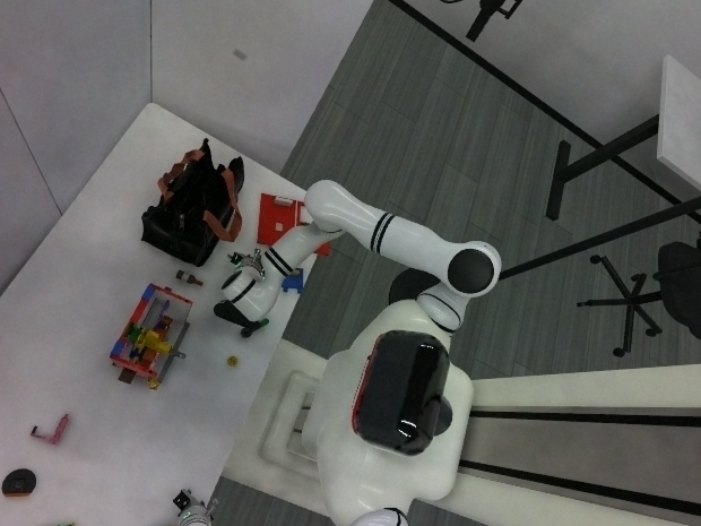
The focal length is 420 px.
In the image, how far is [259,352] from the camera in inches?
40.74

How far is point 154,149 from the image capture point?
1078 mm

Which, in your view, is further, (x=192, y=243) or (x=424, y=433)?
(x=192, y=243)

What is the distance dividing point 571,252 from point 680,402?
1.102 metres

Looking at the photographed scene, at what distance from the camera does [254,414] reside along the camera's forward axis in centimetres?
138.4

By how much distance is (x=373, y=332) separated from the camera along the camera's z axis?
0.688 m

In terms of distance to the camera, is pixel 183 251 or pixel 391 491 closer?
pixel 391 491

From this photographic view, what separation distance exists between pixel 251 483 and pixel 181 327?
2.234 ft

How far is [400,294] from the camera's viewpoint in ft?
6.986

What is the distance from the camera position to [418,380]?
1.647 feet

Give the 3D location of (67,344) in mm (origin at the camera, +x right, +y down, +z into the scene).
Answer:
(-616, 176, 863)

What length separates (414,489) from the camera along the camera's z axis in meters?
0.589

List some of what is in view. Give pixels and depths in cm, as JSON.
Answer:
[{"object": "soda machine cabinet", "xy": [157, 370], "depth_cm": 91.2}, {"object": "black bag", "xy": [204, 220], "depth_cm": 88.6}]

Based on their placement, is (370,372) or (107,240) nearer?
(370,372)

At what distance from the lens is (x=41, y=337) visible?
2.777 feet

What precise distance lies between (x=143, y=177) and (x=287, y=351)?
765mm

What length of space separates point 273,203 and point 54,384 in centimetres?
67.4

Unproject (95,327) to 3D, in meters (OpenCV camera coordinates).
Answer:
(-0.571, 0.144, 0.896)
